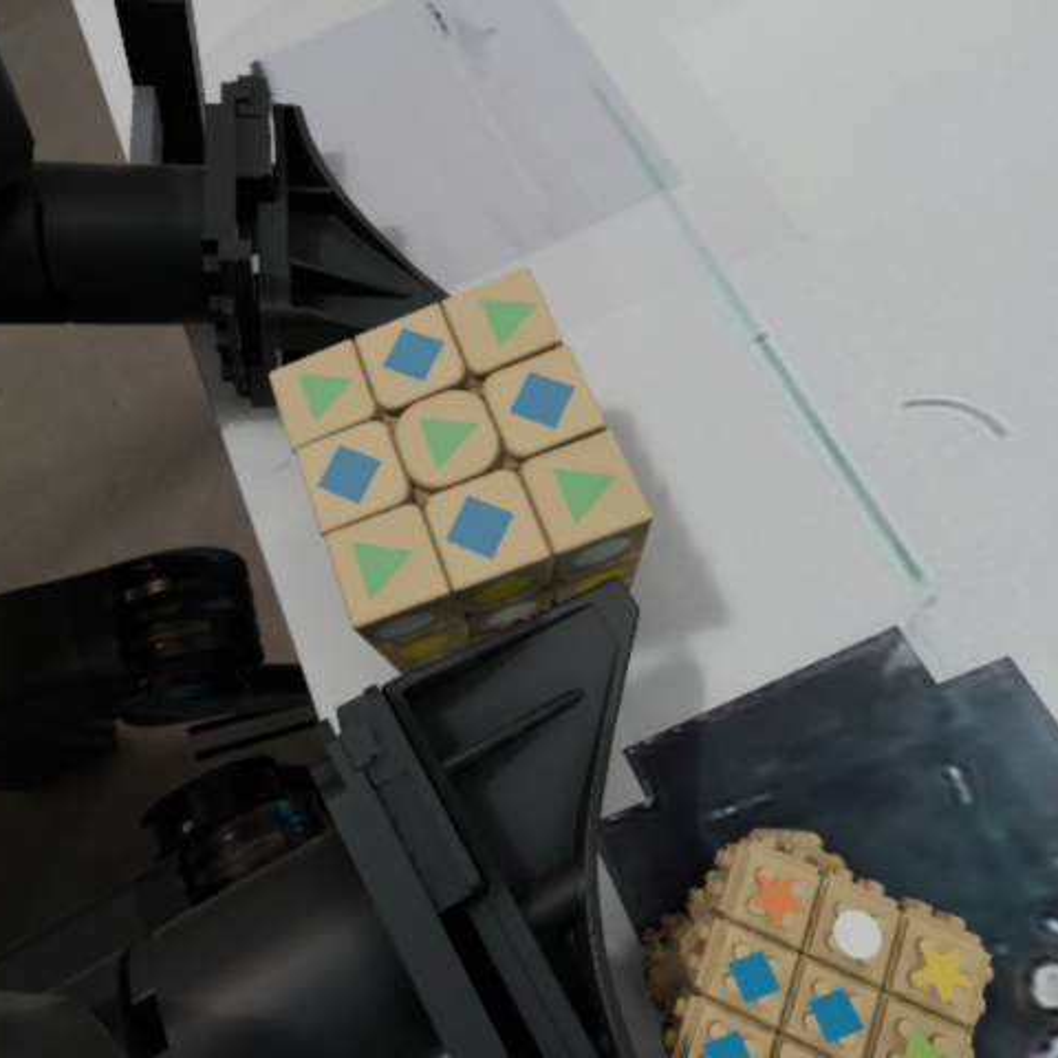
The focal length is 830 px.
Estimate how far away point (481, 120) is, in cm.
39.2
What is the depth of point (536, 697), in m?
0.221
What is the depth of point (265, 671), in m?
0.647
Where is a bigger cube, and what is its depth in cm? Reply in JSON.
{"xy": [483, 422], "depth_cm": 24.1}
